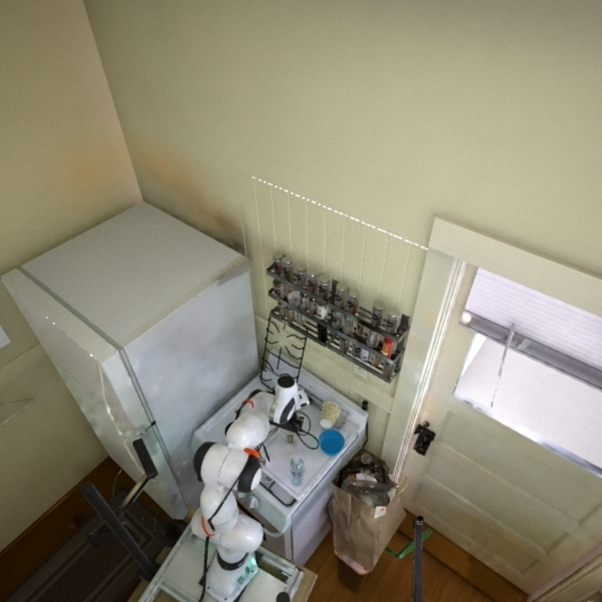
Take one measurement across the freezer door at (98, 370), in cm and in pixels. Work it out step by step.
Actual size ≈ 85.8 cm
Opposite edges: (11, 271), (148, 426)
Size in pixels = √((148 − 11)² + (426 − 271)²) = 207 px
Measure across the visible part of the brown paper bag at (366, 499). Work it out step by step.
Actual size ≈ 44.8 cm
Opposite edges: (337, 549), (388, 465)
Size in pixels = √((388 − 337)² + (549 − 465)²) = 98 px
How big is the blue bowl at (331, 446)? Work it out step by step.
Actual size ≈ 11.8 cm
Opposite edges: (321, 451), (340, 432)
Size in pixels = √((340 − 321)² + (451 − 432)²) = 27 px
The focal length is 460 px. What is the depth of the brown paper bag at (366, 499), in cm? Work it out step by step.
Depth = focal length × actual size / size in pixels = 460 × 44.8 / 98 = 210.3 cm
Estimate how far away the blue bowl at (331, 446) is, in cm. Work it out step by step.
Depth = focal length × actual size / size in pixels = 460 × 11.8 / 27 = 201.0 cm
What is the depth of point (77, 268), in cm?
192.9
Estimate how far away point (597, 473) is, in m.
1.662
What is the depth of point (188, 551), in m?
1.854
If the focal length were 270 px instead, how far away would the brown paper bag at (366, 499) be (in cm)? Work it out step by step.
Depth = focal length × actual size / size in pixels = 270 × 44.8 / 98 = 123.4 cm
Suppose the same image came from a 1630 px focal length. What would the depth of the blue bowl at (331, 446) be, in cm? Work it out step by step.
Depth = focal length × actual size / size in pixels = 1630 × 11.8 / 27 = 712.4 cm
